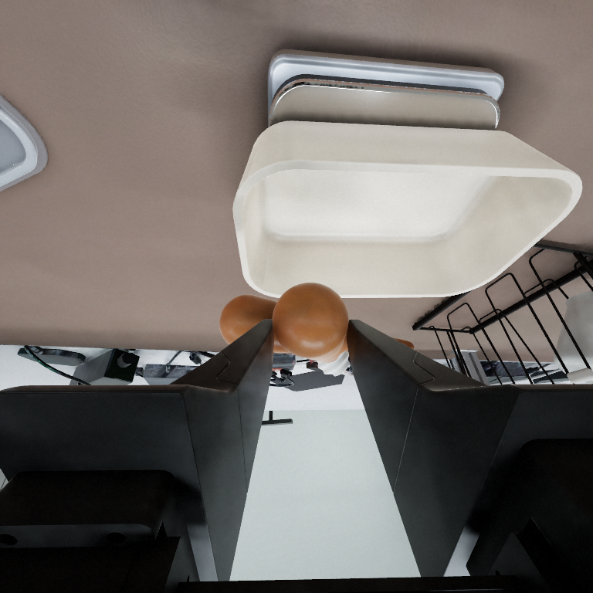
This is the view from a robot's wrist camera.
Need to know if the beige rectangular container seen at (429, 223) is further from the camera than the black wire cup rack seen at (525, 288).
No.

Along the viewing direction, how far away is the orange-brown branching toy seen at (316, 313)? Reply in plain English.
92 millimeters from the camera.

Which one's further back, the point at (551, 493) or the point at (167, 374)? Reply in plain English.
The point at (167, 374), by depth.

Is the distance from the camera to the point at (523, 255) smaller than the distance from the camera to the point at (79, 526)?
No.

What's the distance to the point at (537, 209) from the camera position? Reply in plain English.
The camera is 175 millimeters from the point at (537, 209).

